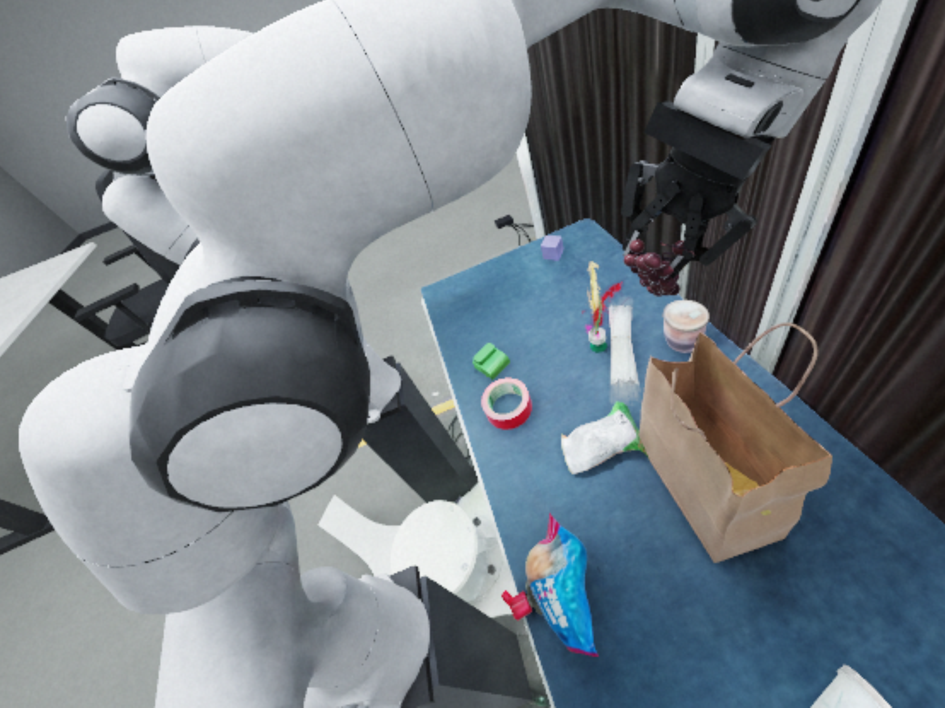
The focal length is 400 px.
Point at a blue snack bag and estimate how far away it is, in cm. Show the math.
Position in the image: (572, 616)
Edges: (530, 590), (585, 583)
Size in pixels = √((585 − 530)² + (590 − 583)²) = 55 px
Actual size ≈ 7.6 cm
Distance from the camera = focal length × actual size ÷ size in pixels = 400 × 7.6 ÷ 55 = 55.3 cm
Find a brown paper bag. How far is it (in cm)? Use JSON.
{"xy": [683, 408], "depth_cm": 50.3}
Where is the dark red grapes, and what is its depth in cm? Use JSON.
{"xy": [642, 263], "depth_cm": 43.7}
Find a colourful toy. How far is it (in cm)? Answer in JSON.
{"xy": [602, 321], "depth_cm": 83.9}
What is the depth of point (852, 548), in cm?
55.9
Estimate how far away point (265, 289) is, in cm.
16.9
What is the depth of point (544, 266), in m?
1.170
